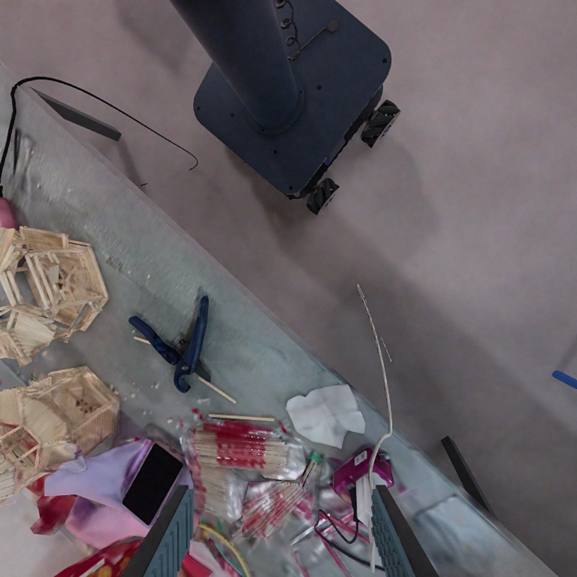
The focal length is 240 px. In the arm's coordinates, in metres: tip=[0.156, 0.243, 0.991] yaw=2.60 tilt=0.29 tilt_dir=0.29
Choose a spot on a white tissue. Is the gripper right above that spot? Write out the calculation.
White tissue: pixel (323, 412)
Spot straight below the gripper: (331, 264)
Error right in the picture ≈ 0.013 m (measured parallel to the ground, though from here the point appears left of the landing spot)
Error up in the picture ≈ -0.172 m
Picture right, in the arm's axes = (cos(yaw), sin(yaw)) = (cos(2.60), sin(2.60)) = (-0.857, 0.516)
Picture up, in the arm's axes = (-sin(yaw), cos(yaw)) = (-0.516, -0.857)
Move = error right · picture right + error up · picture up = 0.013 · (-0.857, 0.516) + (-0.172) · (-0.516, -0.857) = (0.078, 0.154) m
Goal = tip + move = (0.156, 0.243) + (0.078, 0.154) = (0.234, 0.397) m
Length of the move = √(0.078² + 0.154²) = 0.173 m
Lined up (within 0.02 m)? 0.173 ≥ 0.02, so no
